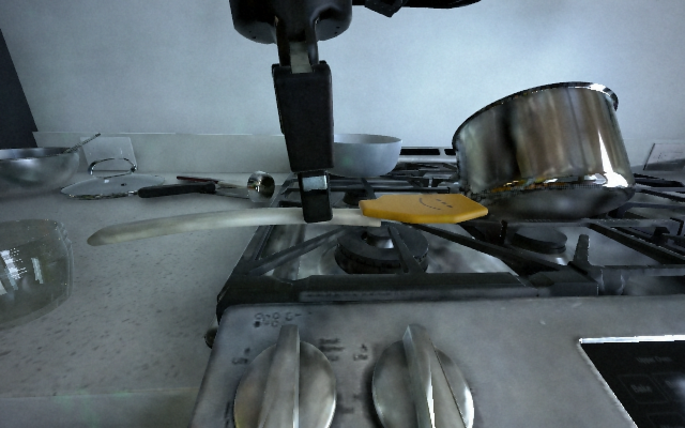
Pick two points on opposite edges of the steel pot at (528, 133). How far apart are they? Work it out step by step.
True size ≈ 14.8 cm
Opposite edges: (523, 89), (550, 219)
Size in pixels = √((550 - 523)² + (219 - 89)²) = 133 px
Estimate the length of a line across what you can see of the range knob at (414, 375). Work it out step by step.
True size ≈ 4.8 cm
Opposite edges: (373, 375), (463, 375)
Size in pixels = 463 - 373 = 90 px
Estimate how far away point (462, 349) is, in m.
0.165
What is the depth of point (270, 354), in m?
0.145
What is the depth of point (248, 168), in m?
0.734
